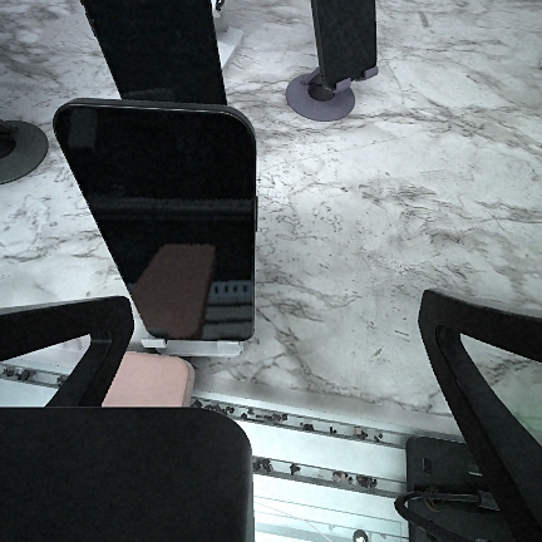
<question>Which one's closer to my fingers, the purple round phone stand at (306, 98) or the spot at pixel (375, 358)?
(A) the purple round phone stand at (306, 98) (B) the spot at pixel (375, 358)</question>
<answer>(B)</answer>
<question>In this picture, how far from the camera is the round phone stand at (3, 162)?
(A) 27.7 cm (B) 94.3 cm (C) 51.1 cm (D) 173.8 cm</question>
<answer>(A)</answer>
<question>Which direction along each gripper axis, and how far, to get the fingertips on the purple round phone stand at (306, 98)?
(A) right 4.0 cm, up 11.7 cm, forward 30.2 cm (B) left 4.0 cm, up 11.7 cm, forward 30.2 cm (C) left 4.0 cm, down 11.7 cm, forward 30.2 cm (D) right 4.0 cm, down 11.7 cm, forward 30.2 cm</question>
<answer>(A)</answer>
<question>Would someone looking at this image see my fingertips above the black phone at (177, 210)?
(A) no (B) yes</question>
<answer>(A)</answer>
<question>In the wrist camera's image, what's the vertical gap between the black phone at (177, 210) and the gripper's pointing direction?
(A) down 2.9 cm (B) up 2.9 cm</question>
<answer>(B)</answer>
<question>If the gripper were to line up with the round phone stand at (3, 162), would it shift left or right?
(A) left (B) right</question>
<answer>(A)</answer>
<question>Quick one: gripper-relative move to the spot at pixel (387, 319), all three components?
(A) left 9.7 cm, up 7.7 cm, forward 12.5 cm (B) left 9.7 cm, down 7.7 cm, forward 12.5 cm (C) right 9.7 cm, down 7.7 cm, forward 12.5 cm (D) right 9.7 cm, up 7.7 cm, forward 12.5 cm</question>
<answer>(C)</answer>
